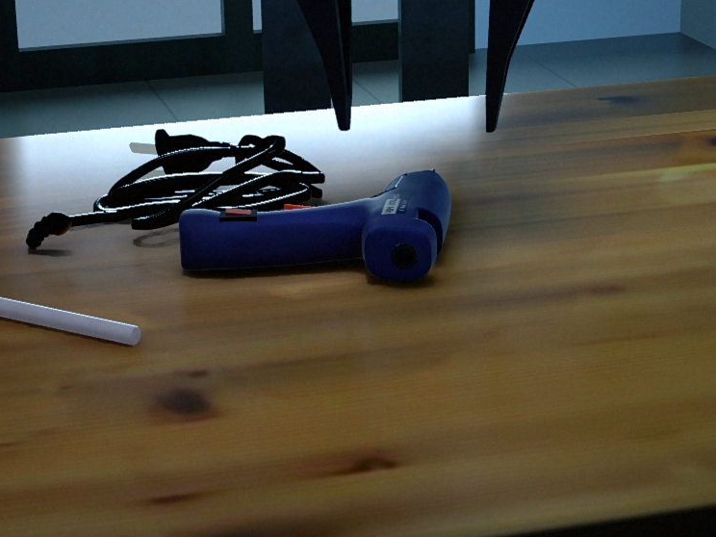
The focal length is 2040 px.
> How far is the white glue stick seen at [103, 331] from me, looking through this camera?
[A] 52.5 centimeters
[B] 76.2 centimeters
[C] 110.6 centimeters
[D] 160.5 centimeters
B
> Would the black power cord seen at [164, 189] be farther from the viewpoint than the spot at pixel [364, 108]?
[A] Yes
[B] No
B
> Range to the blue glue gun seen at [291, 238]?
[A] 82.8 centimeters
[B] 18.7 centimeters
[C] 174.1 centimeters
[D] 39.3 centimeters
A
